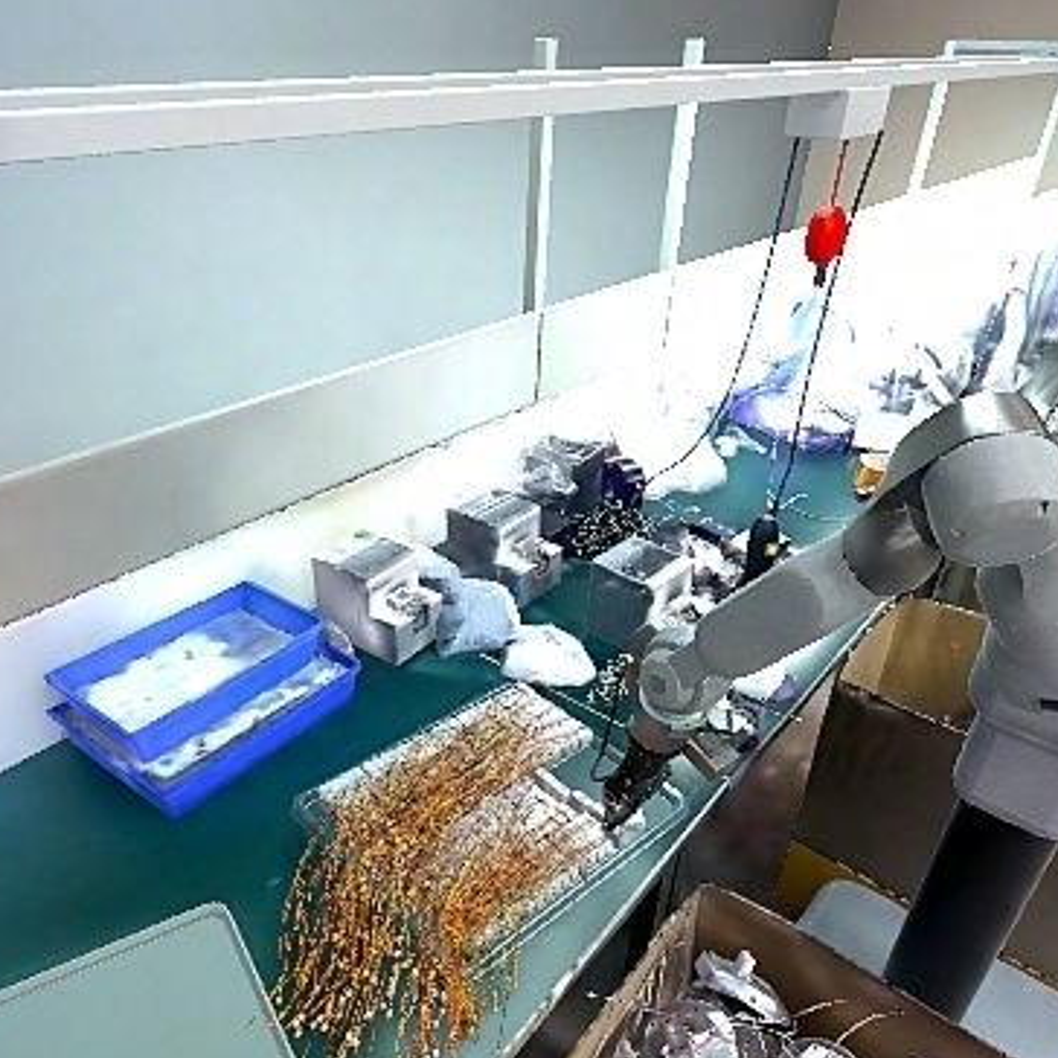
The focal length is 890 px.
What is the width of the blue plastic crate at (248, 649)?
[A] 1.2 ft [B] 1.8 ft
[A] 1.2 ft
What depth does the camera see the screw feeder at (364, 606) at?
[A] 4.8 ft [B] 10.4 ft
[A] 4.8 ft
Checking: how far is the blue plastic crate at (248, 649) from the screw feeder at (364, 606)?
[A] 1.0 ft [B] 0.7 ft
[B] 0.7 ft
